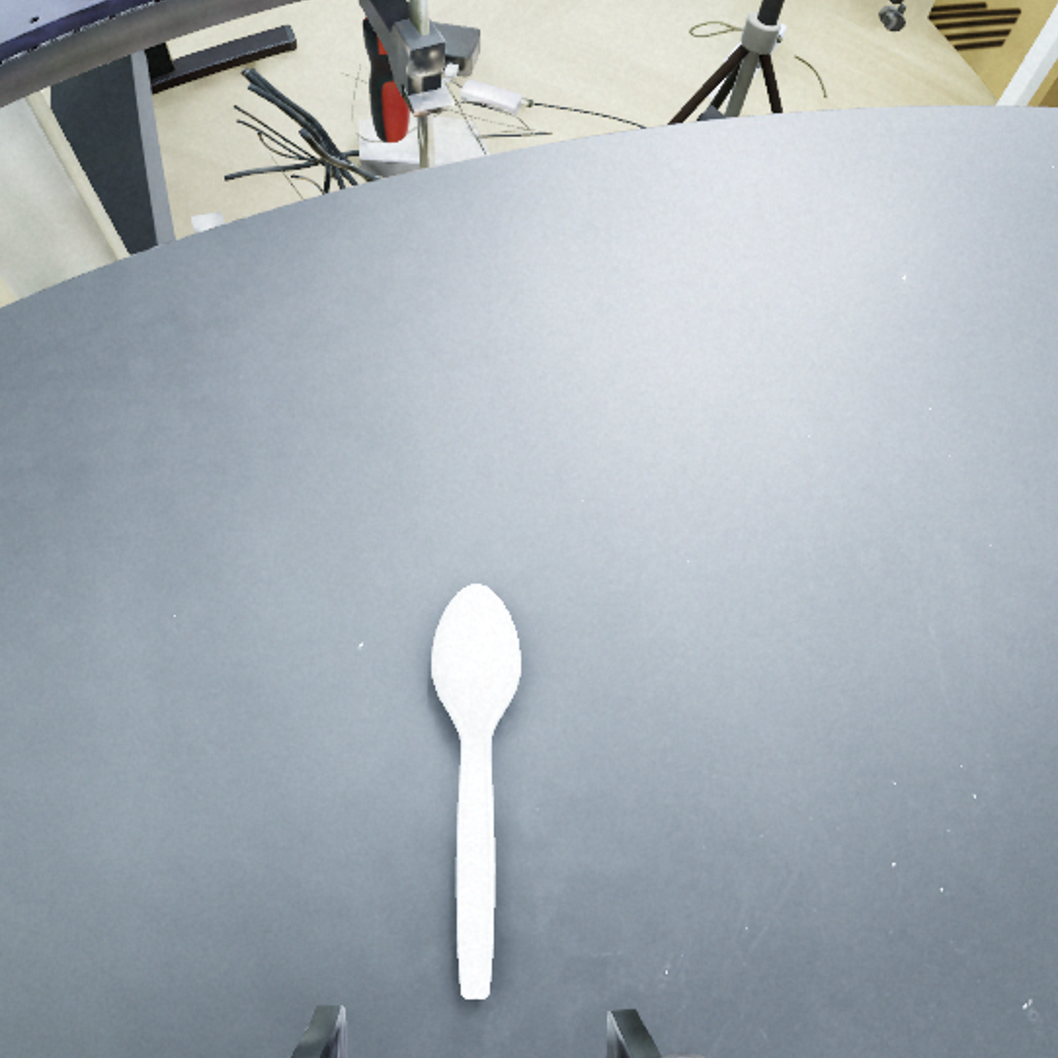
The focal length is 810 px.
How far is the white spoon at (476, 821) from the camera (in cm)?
28.2
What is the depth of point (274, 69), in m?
1.385
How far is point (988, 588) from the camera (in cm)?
29.4
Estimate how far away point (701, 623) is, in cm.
29.0
